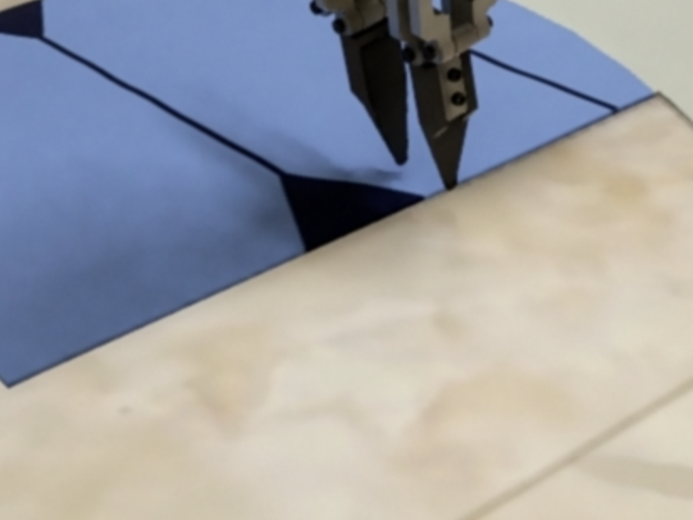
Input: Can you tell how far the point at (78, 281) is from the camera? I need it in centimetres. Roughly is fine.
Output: approx. 53 cm
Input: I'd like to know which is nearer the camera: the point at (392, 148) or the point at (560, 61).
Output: the point at (392, 148)
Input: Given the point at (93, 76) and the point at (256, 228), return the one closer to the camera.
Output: the point at (256, 228)
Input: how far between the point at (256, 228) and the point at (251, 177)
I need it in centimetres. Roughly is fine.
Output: approx. 4 cm
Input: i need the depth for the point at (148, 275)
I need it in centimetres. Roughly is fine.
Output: approx. 53 cm
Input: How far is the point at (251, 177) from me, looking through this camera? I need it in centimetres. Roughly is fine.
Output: approx. 59 cm
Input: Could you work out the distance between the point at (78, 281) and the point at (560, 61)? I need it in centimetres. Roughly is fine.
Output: approx. 26 cm
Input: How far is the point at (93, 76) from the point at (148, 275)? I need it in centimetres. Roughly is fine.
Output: approx. 19 cm
